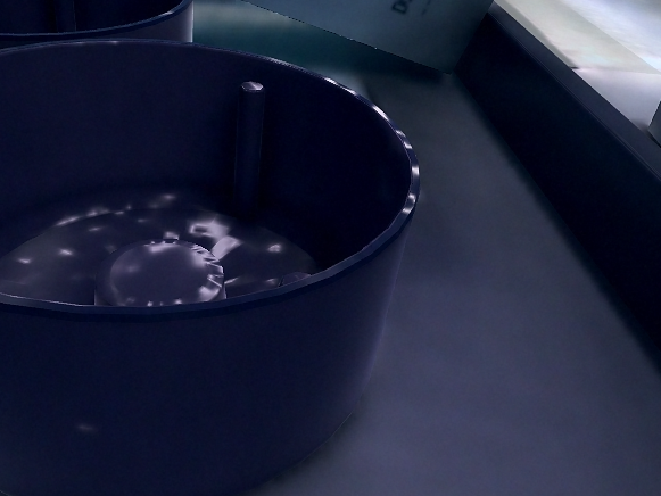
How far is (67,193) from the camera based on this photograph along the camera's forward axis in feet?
0.497

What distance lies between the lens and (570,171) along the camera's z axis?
0.184 m

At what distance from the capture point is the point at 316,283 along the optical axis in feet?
0.268

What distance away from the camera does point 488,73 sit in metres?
0.242

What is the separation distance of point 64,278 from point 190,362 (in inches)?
2.70

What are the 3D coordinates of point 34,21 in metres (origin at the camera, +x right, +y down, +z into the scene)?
(-0.097, -0.074, 0.212)

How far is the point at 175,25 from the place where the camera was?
0.529 feet

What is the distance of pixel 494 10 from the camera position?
9.76 inches

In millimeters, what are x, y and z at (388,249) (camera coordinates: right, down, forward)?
(8, 0, 93)

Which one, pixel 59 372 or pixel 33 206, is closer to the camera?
pixel 59 372

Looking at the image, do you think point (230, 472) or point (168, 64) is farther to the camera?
point (168, 64)

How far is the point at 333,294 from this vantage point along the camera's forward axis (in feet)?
0.280

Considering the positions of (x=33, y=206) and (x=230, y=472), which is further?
(x=33, y=206)

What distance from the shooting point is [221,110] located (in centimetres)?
15.1

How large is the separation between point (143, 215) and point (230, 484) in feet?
0.260

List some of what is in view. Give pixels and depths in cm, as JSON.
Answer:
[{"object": "dark round housing", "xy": [212, 259], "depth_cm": 13.1}, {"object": "dark rail", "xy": [642, 224], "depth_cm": 15.2}]

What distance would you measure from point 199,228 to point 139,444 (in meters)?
0.076

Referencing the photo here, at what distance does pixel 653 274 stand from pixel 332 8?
0.146m
